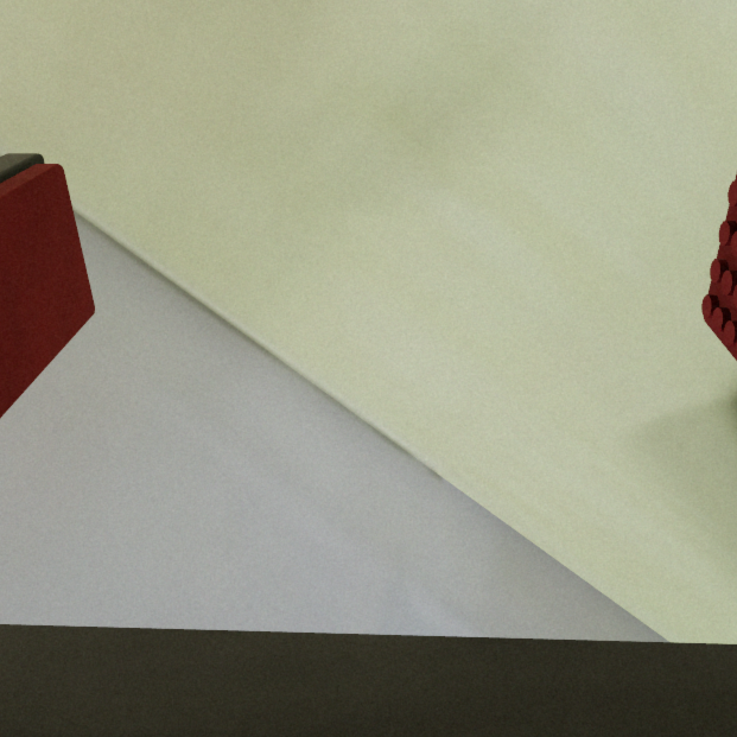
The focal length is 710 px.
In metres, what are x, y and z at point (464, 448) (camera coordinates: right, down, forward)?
(0.048, 0.040, 0.356)

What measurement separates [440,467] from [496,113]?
7.76 inches

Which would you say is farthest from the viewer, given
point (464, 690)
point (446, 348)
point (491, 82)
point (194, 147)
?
point (446, 348)

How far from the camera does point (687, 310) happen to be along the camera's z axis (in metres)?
0.26

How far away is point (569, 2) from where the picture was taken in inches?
7.85

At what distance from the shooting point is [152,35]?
241mm

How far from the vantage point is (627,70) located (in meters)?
0.21

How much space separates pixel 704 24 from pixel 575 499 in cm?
23.3

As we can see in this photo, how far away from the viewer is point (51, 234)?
8.9 centimetres

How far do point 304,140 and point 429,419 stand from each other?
15.1 cm

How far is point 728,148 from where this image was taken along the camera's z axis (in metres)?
0.22

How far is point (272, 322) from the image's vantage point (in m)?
0.33

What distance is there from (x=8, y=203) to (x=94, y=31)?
201 millimetres

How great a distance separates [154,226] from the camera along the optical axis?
0.30 metres

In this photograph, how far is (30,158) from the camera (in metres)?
0.09

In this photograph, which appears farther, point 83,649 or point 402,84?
point 402,84

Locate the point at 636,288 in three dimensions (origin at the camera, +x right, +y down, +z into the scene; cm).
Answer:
(10.0, -3.0, 26.2)

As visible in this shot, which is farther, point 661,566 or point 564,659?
point 661,566

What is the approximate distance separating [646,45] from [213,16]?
13.6cm

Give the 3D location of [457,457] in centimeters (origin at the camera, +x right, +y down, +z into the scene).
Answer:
(4.6, 4.5, 36.3)

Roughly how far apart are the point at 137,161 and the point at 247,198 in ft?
0.15

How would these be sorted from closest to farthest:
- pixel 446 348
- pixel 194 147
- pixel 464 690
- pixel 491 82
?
pixel 464 690 < pixel 491 82 < pixel 194 147 < pixel 446 348

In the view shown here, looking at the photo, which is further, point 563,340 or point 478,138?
point 563,340
